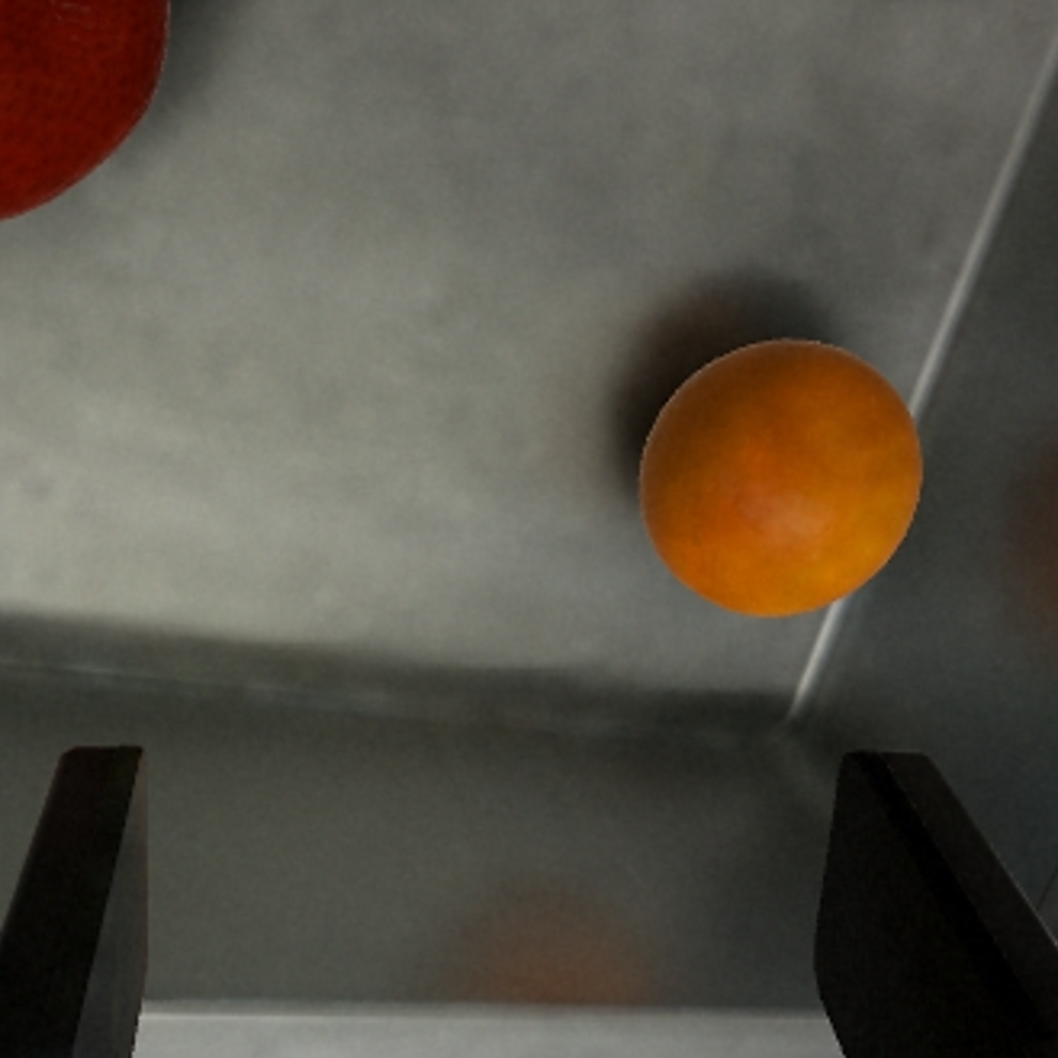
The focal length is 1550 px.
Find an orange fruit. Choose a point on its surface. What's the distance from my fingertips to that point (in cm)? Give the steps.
Where the fingertips would meet: pixel (478, 854), depth ≈ 12.2 cm
Orange fruit: pixel (802, 500), depth ≈ 22.0 cm
Ahead = object depth - fingertip depth = 22.0 - 12.2 = 9.8 cm
Right of the fingertips ≈ 5.4 cm
Down from the fingertips ≈ -3.5 cm
Distance = √(ahead² + right² + down²) = √(9.8² + 5.4² + (-3.5)²) = 11.7 cm
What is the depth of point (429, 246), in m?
0.228
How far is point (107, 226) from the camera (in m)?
0.213
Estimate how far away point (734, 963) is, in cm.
22.6
